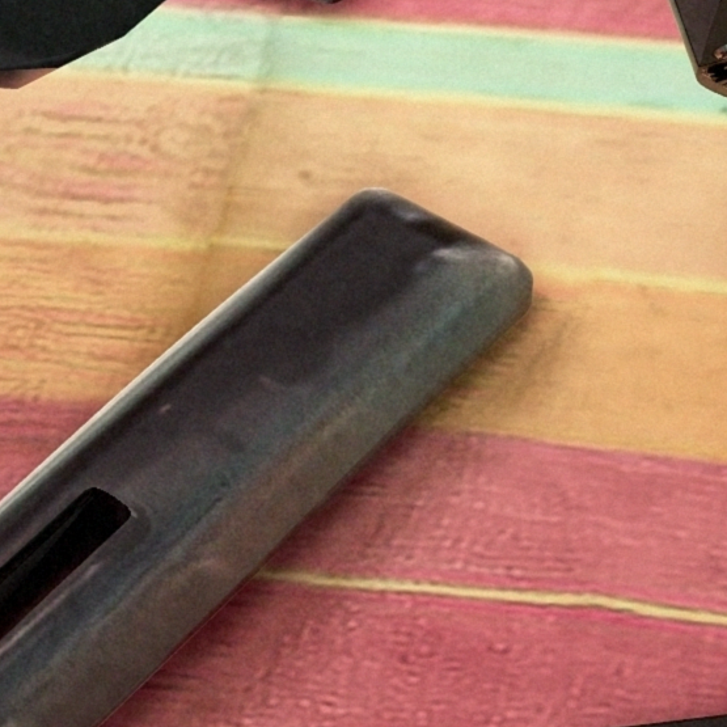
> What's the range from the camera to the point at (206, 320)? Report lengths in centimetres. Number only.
75.3
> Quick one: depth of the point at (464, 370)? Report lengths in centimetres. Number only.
75.5
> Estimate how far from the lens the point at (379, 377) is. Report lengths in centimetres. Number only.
73.9
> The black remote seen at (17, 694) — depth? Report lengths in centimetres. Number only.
69.1
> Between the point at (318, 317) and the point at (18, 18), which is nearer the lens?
point at (18, 18)
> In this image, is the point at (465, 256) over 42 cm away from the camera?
Yes
